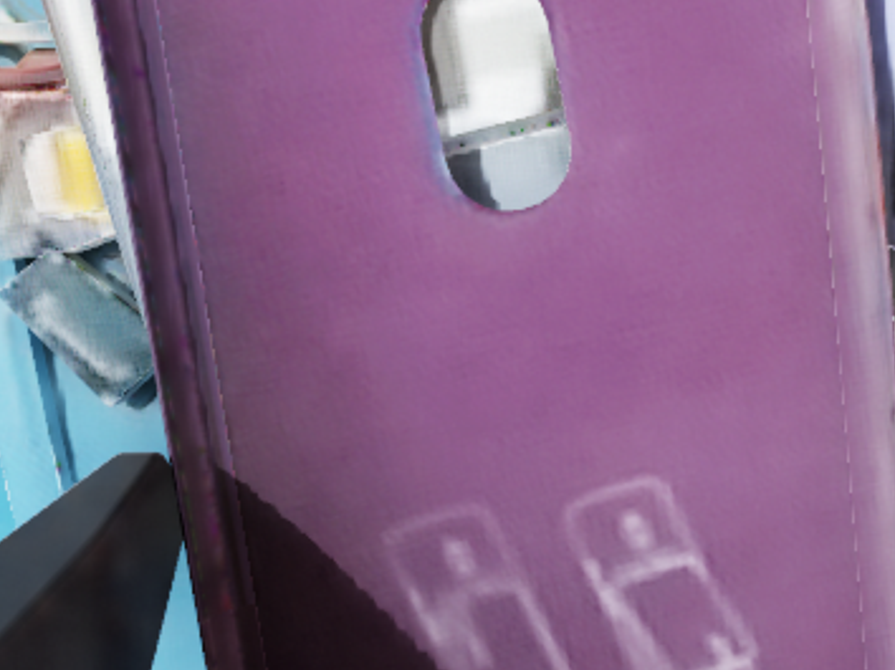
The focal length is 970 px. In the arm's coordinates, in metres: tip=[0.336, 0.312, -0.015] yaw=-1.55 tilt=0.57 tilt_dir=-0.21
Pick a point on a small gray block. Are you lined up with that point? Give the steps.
Small gray block: at (46, 294)
Spot straight below the gripper: (604, 483)
Error right in the image ≈ -0.061 m
Error up in the image ≈ 0.018 m
Image right, in the arm's axes = (cos(yaw), sin(yaw)) = (cos(-1.55), sin(-1.55)) = (0.021, -1.000)
Image up, in the arm's axes = (-sin(yaw), cos(yaw)) = (1.000, 0.021)
Move = error right * image right + error up * image up = -0.061 * (0.021, -1.000) + 0.018 * (1.000, 0.021) = (0.017, 0.061) m
New position = tip + move = (0.336, 0.312) + (0.017, 0.061) = (0.353, 0.373) m
Length of the move = sqrt(0.017^2 + 0.061^2) = 0.063 m
Lined up (within 0.02 m)? 0.063 >= 0.02, so no
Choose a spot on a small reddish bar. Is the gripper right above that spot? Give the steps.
Small reddish bar: at (31, 82)
Spot straight below the gripper: (604, 483)
Error right in the image ≈ -0.059 m
Error up in the image ≈ 0.041 m
Image right, in the arm's axes = (cos(yaw), sin(yaw)) = (cos(-1.55), sin(-1.55)) = (0.021, -1.000)
Image up, in the arm's axes = (-sin(yaw), cos(yaw)) = (1.000, 0.021)
Move = error right * image right + error up * image up = -0.059 * (0.021, -1.000) + 0.041 * (1.000, 0.021) = (0.040, 0.060) m
New position = tip + move = (0.336, 0.312) + (0.040, 0.060) = (0.376, 0.372) m
Length of the move = sqrt(0.040^2 + 0.060^2) = 0.072 m
Lined up (within 0.02 m)? 0.072 >= 0.02, so no
